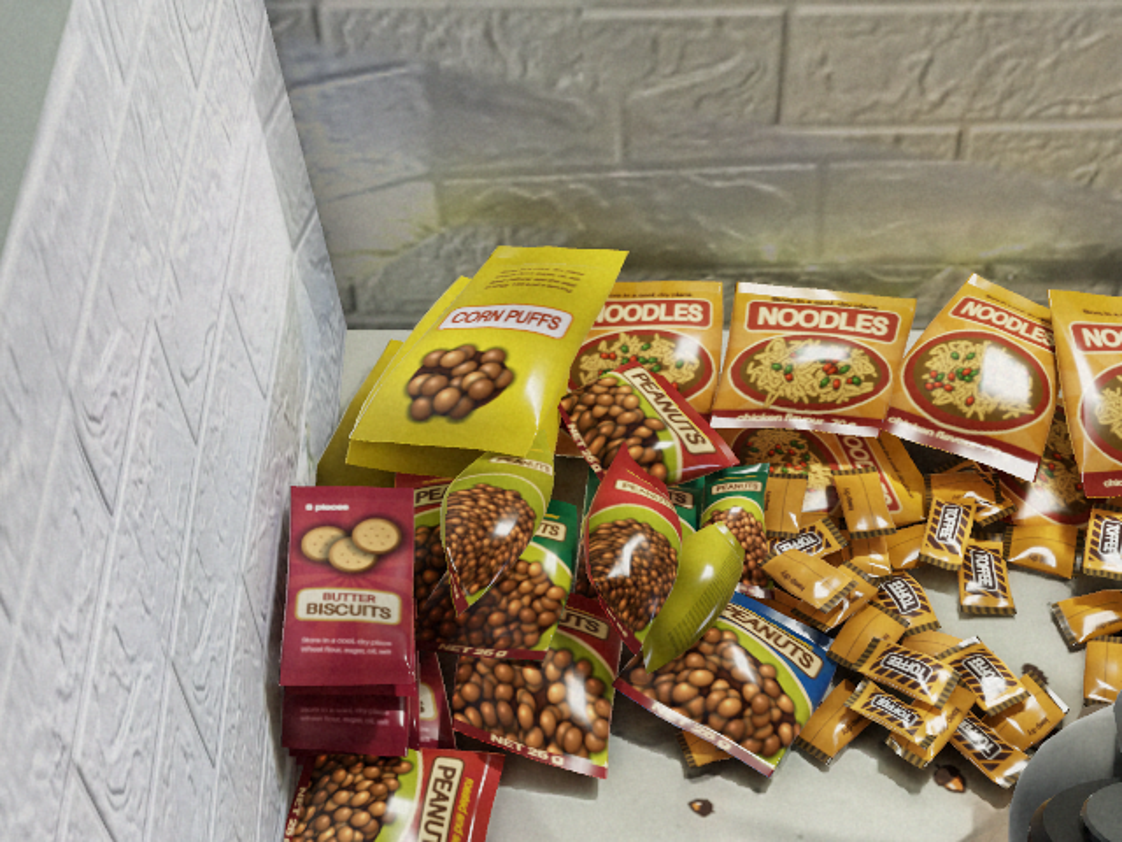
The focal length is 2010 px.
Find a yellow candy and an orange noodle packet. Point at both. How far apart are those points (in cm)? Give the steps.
Yellow candy: pixel (989, 592), depth ≈ 110.0 cm
Orange noodle packet: pixel (768, 374), depth ≈ 112.4 cm
Gap across the image ≈ 16.9 cm
Depth gap = 112.4 - 110.0 = 2.4 cm
Distance = sqrt(gap across the image^2 + depth gap^2) = sqrt(16.9^2 + 2.4^2) = 17.1 cm
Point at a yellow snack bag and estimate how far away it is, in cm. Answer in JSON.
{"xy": [518, 376], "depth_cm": 106.2}
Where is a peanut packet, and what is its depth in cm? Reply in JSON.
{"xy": [644, 425], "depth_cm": 109.7}
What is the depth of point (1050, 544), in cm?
111.7
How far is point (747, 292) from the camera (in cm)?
115.2
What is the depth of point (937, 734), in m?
1.021
